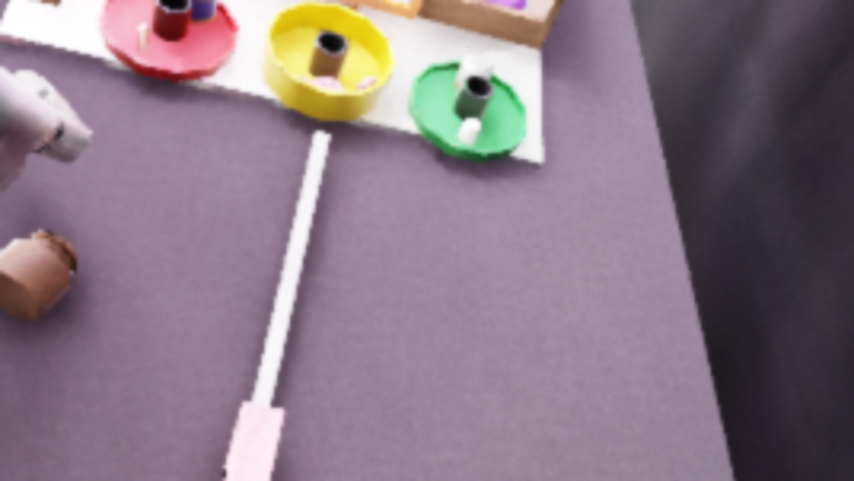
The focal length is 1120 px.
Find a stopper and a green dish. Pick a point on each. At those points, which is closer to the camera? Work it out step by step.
Stopper: pixel (23, 262), depth ~ 49.4 cm
Green dish: pixel (450, 119), depth ~ 67.4 cm
Comparison: 49.4 < 67.4
Closer to the camera: stopper
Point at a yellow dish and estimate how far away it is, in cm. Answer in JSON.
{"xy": [294, 43], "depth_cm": 66.4}
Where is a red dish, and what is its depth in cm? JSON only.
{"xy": [173, 52], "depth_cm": 62.6}
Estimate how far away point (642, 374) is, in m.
0.623
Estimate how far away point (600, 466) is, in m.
0.578
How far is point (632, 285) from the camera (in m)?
0.661
